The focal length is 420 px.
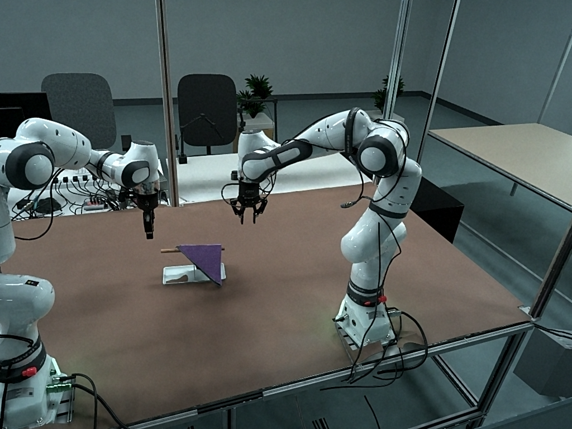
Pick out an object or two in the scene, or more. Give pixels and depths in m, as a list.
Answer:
- purple towel [200,256]: 1.601 m

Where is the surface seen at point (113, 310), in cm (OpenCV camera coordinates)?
(-61.1, 34.2, 148.3)

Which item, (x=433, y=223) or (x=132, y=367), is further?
(x=433, y=223)

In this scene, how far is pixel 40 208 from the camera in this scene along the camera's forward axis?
79.06 inches

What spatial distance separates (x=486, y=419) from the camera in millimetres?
2042

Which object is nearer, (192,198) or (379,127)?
(379,127)

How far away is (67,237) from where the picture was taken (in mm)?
1850

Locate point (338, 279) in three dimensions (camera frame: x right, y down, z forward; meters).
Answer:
(0.216, 0.267, 1.727)

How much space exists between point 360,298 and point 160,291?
2.458 ft

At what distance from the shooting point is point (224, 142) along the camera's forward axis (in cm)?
342.7

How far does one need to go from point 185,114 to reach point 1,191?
2439mm

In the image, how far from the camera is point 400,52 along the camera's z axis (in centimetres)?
214.5

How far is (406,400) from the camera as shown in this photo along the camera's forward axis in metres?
2.105

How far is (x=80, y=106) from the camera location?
9.946ft

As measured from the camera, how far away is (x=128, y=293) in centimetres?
156.4

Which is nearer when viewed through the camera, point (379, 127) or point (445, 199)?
point (379, 127)

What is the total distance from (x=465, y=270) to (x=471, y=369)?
80.5 centimetres

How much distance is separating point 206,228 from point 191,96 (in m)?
1.616
